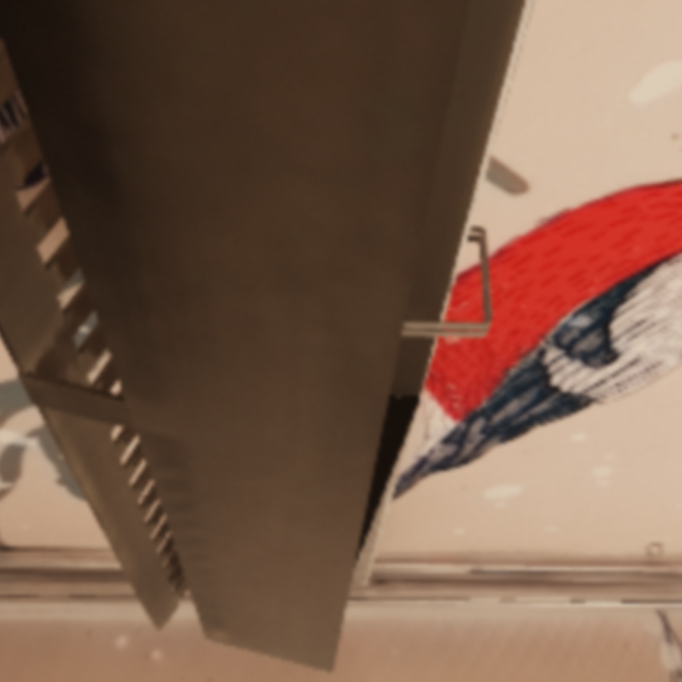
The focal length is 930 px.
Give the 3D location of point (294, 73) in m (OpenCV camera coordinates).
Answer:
(-0.004, -0.025, 0.084)

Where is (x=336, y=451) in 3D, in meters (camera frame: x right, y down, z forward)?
(0.000, 0.018, 0.158)

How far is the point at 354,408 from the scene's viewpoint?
5.58 inches

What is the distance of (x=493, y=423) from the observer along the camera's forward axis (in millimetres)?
565

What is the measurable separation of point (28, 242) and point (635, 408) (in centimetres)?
46.5

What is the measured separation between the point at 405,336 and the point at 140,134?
0.828 ft

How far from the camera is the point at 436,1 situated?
73 millimetres

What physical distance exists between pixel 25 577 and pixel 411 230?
0.699 meters

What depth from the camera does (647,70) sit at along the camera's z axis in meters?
0.312

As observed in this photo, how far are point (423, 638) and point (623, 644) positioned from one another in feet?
0.533

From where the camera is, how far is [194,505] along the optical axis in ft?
0.665

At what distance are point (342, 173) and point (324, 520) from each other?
10.9 centimetres

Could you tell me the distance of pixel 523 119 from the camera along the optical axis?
1.100ft

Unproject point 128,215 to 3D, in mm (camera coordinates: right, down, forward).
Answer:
(-25, -15, 113)

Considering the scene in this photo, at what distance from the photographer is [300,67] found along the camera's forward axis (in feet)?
0.274

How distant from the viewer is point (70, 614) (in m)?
0.753

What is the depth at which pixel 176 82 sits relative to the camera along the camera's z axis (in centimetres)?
9.0
